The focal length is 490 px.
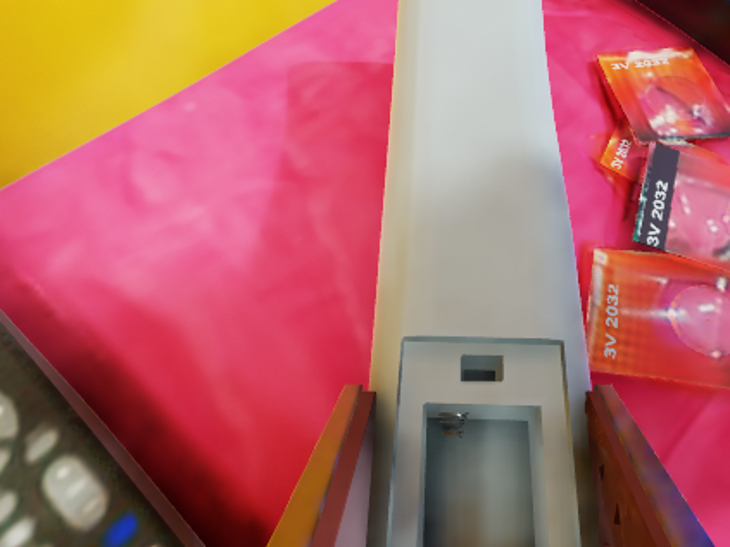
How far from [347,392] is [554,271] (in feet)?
0.168

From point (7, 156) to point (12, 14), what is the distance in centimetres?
5.7

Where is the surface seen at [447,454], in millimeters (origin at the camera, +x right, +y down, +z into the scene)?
(19, 39, 104)

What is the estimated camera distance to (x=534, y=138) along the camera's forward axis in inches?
4.77

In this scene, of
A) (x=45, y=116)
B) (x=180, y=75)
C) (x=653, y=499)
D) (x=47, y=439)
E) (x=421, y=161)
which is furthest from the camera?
(x=180, y=75)

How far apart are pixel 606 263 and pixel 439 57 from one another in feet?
0.279

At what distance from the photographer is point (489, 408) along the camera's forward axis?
9.7cm

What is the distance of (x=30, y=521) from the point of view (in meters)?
0.137

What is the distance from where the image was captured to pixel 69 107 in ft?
0.760

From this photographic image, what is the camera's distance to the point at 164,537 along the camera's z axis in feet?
0.418

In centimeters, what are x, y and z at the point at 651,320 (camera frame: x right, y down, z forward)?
(9.3, 1.5, 14.2)

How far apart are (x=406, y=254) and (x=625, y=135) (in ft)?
0.399

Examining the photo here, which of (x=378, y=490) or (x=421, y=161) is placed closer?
(x=378, y=490)

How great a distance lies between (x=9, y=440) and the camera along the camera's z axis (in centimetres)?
14.8

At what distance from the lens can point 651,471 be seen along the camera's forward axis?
0.227 ft

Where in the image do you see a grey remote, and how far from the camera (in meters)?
(503,295), 0.102 meters

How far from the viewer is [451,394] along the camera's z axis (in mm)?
97

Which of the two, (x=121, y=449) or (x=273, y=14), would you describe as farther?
(x=273, y=14)
